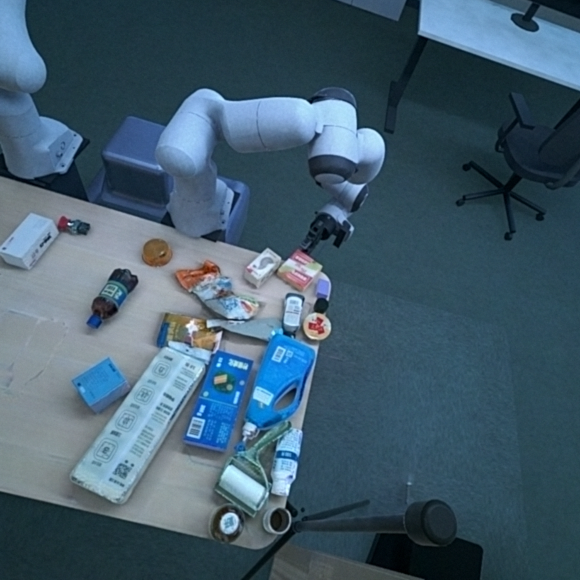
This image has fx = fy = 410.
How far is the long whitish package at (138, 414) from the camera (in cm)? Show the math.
True size ≈ 11.6 cm
Opposite edges: (121, 404), (168, 432)
Size in pixels = √((168 - 121)² + (432 - 404)²) = 55 px
Depth = focal length · true size / size in pixels = 410 · 11.6 / 55 = 86.5 cm
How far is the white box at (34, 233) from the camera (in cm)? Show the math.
True size ≈ 14.3 cm
Opposite edges: (10, 263), (48, 218)
Size in pixels = √((48 - 10)² + (263 - 218)²) = 59 px
Depth = focal length · true size / size in pixels = 410 · 14.3 / 59 = 99.4 cm
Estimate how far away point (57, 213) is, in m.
1.142
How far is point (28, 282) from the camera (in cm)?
102.4
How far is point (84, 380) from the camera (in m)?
0.872
